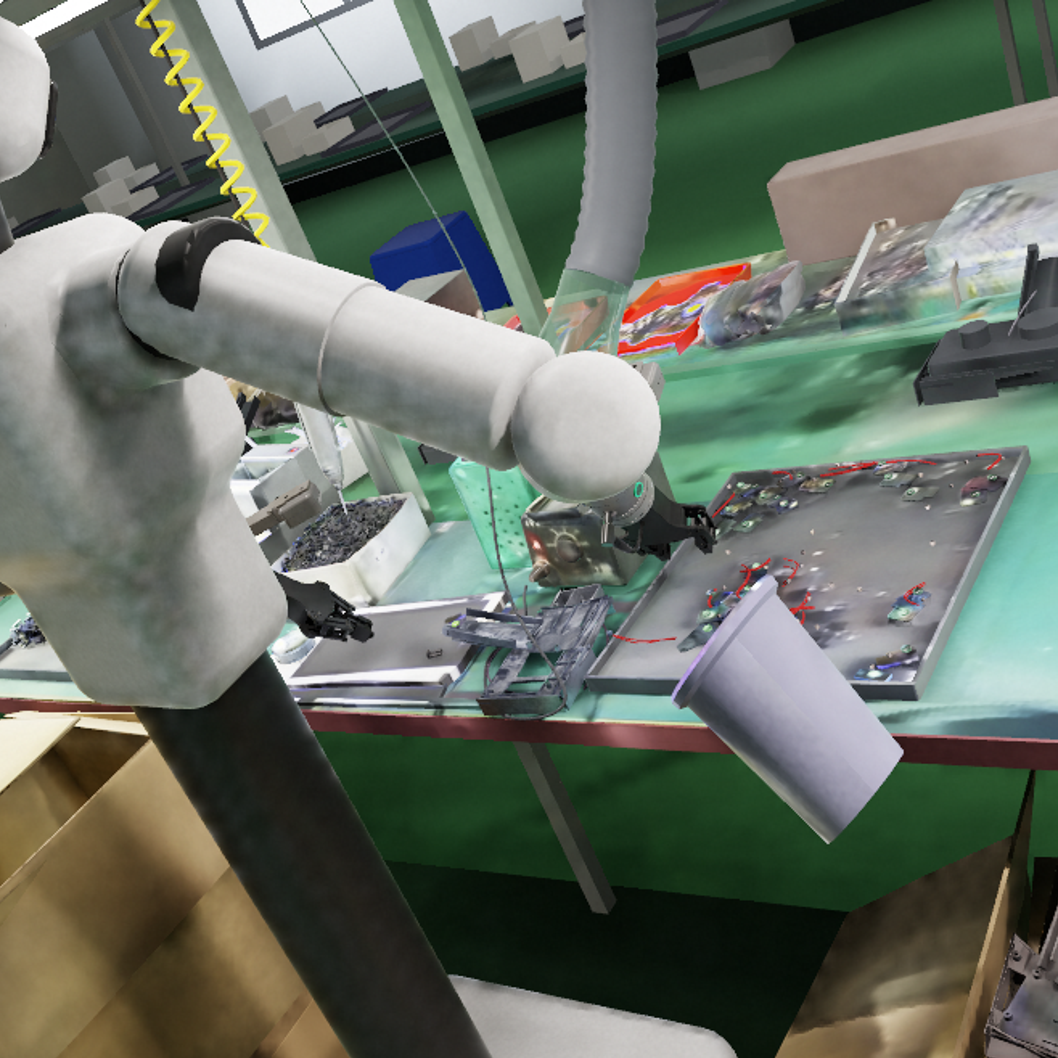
1. narrower than 23 centimetres, the light lavender bucket at [732, 684]?
yes
2. length the light lavender bucket at [732, 684] please
[centimetres] Roughly is fine.
18
3. Give me the direct distance from the fume extraction hose at [613, 114] to the light lavender bucket at [732, 684]. [centimetres] Roughly is fine.
65
